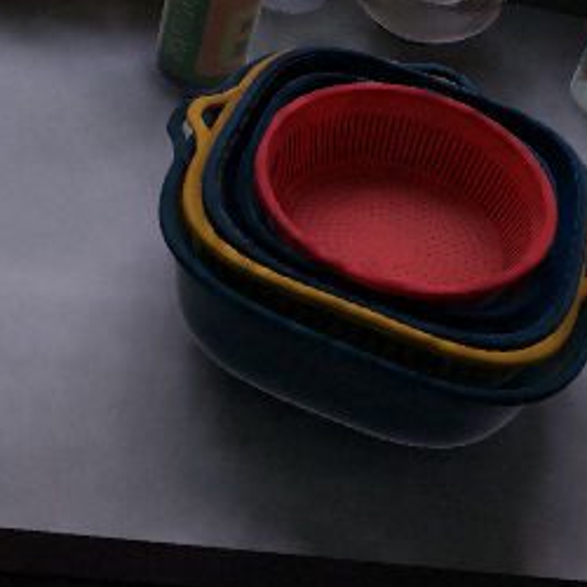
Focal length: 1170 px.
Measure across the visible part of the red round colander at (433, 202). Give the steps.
Real size ≈ 17.1 cm
Opposite edges: (265, 135), (549, 249)
Size in pixels = √((549 - 265)² + (249 - 135)²) = 306 px
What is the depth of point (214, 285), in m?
0.582
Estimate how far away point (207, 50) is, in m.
0.827
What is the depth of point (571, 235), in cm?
66.8
